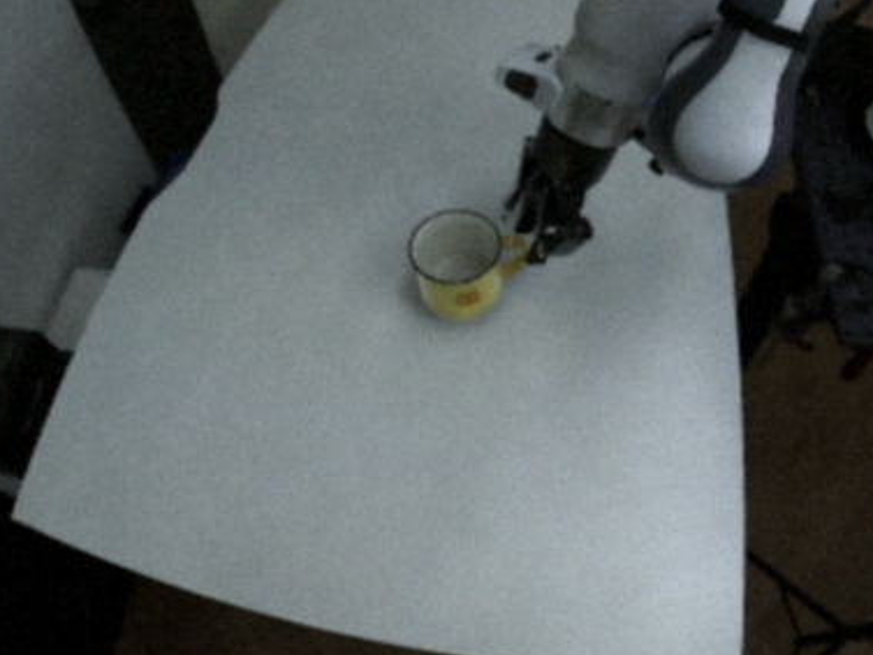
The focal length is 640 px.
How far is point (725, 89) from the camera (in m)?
0.377
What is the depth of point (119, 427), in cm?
60.4
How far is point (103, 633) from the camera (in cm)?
97.8
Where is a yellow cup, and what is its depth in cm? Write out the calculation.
Position in the image: (455, 288)
Edge pixels: (419, 226), (497, 291)
Apparent span = √((497 − 419)² + (291 − 226)²) = 102 px
True span ≈ 10.8 cm
Depth = focal length × true span ÷ apparent span = 640 × 10.8 ÷ 102 = 67.8 cm
